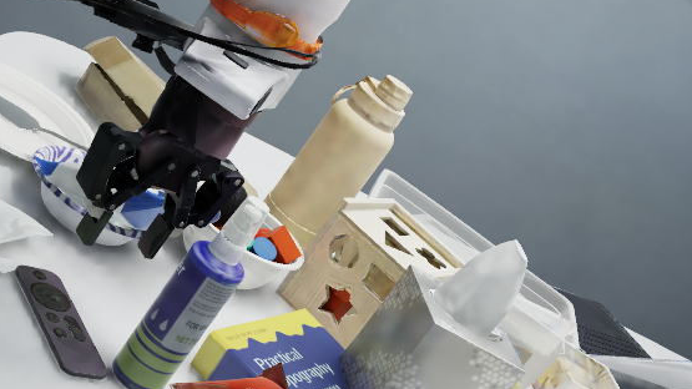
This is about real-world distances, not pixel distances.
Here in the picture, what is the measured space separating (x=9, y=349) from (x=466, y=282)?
42.1 cm

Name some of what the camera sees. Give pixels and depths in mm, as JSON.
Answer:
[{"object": "remote", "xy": [51, 302], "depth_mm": 983}, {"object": "silver tissue box", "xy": [449, 379], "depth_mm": 1050}, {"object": "purple spray bottle", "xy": [208, 286], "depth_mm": 922}]

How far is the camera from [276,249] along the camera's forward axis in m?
1.237

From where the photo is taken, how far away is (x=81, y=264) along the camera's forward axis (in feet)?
3.577

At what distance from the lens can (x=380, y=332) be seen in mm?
1104

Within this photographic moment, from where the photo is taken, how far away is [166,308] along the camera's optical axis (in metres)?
0.935

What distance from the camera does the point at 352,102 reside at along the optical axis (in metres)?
1.381

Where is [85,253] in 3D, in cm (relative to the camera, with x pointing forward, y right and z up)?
(111.4, -25.8, -5.9)

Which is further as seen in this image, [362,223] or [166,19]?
[362,223]

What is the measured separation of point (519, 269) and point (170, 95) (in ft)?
1.252

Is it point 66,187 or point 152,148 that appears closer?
point 152,148

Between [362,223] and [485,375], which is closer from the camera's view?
[485,375]

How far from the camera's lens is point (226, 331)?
105.6 cm

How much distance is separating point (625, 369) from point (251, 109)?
122.3cm

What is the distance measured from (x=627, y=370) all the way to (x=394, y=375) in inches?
37.16

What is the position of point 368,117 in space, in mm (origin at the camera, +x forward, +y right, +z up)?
(1369, 27, 93)

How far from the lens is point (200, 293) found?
924mm

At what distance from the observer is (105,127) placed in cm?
87.4
